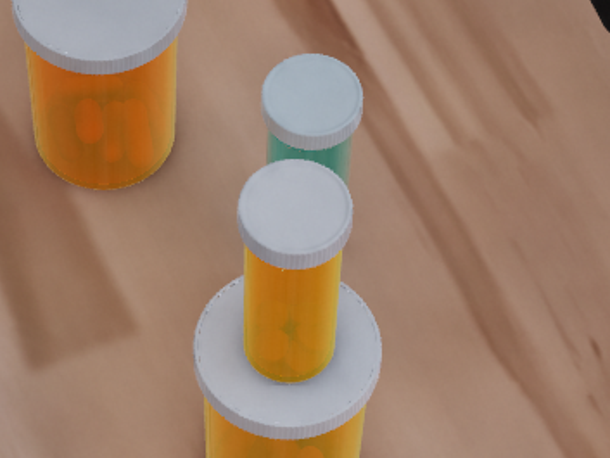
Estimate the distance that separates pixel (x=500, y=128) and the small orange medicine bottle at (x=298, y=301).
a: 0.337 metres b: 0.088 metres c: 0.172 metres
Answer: c
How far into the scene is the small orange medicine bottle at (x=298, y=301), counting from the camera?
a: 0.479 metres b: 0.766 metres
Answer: b
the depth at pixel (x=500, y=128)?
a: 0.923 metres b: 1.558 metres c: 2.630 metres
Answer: a
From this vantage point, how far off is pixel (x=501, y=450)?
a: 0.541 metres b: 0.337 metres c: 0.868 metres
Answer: c
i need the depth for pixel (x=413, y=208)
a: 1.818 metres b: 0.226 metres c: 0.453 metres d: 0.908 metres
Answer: d
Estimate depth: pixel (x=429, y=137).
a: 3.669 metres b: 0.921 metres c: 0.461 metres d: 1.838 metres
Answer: b
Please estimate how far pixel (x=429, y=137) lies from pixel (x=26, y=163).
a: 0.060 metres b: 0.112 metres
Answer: b
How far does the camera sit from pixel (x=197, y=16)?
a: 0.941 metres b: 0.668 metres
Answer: a
